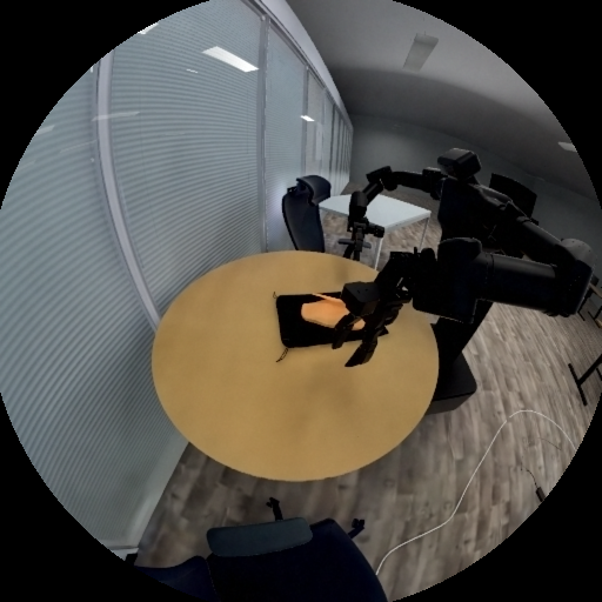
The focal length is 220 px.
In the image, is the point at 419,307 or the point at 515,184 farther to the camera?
the point at 515,184

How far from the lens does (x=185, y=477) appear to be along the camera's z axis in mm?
761

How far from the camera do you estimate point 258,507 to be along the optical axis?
27.56 inches

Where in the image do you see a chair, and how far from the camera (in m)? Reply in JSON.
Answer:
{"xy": [299, 212], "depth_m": 1.307}

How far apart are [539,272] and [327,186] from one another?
126.9 cm

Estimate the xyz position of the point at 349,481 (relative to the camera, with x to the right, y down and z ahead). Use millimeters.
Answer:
(250, 926, 821)

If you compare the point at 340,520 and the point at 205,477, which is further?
the point at 205,477

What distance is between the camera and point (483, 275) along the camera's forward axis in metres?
0.23

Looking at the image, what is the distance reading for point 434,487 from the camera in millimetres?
714

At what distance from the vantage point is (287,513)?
2.249 feet

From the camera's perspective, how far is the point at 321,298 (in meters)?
0.78

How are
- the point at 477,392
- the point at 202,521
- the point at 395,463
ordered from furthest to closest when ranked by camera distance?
the point at 477,392 > the point at 395,463 > the point at 202,521

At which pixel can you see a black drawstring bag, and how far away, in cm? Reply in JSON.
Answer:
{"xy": [291, 334], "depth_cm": 65.5}

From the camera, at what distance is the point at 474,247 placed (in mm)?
233

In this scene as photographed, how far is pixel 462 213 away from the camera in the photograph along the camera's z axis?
53.0 cm

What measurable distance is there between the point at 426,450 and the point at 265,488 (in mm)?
921

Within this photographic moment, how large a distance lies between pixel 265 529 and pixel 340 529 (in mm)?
294

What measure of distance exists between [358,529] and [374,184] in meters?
1.66

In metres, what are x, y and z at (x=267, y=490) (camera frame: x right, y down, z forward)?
(-0.167, 0.945, 0.778)
